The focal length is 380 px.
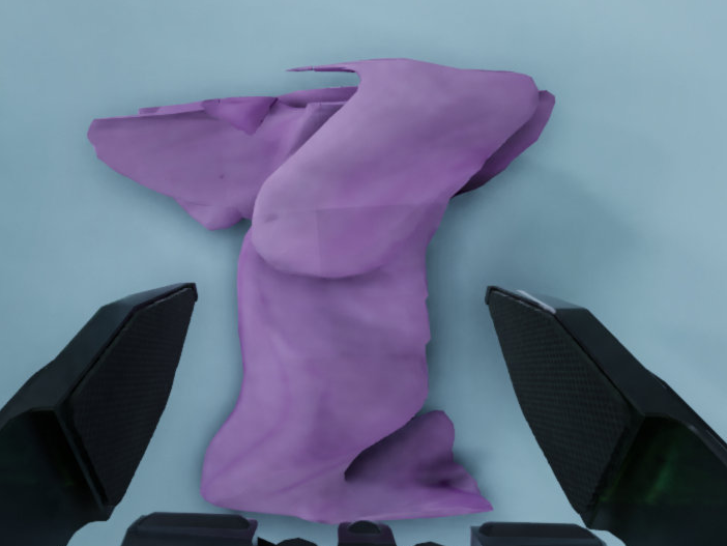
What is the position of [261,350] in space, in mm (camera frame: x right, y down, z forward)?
(-36, 25, 131)

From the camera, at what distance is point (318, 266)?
0.109 meters

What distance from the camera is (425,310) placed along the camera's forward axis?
0.119 meters

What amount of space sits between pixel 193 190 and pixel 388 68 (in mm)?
78

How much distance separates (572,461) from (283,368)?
0.273 feet

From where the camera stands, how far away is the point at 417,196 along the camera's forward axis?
10.9cm

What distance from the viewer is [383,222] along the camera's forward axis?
10.8cm

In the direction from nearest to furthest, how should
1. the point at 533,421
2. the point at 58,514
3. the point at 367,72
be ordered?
1. the point at 58,514
2. the point at 533,421
3. the point at 367,72

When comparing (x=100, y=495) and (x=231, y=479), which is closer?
(x=100, y=495)

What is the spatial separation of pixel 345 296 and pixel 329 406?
0.117 ft

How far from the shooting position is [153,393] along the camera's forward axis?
0.266 feet

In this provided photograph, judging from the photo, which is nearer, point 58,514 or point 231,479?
point 58,514

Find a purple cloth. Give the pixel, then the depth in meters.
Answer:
(330,297), 0.120 meters

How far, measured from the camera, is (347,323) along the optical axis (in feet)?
0.400

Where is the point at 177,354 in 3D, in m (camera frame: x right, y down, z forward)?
(-0.047, 0.020, 0.093)

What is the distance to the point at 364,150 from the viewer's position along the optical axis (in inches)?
4.13

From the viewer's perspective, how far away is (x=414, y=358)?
123 mm

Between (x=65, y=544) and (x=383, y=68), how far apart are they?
128 mm
